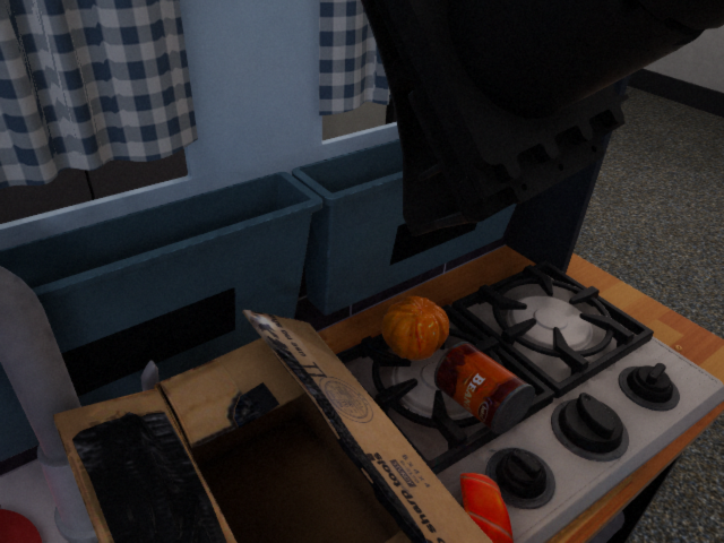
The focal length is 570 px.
Between the orange can seen at <506, 406> and the orange toy pumpkin seen at <419, 326>, the distance is ninety-eight millimetres.
The estimated distance from the spot at pixel <568, 345> to the stove knob seen at <597, 422> is one hundred four millimetres.
In camera coordinates, the stove knob seen at <597, 422> has a depth of four hundred thirty-seven millimetres.
The distance separating the spot at pixel <561, 506> and the spot at pixel <273, 225> is roughly two hundred eighty-five millimetres.
The real-world distance between the spot at pixel <70, 114> and the spot at pixel <327, 382> is approximately two hundred seven millimetres.
Straight-line distance, the spot at pixel <413, 71> to the spot at pixel <424, 356>: three hundred thirteen millimetres.
Judging by eye, the spot at pixel <568, 345> is five hundred twenty-nine millimetres from the camera.
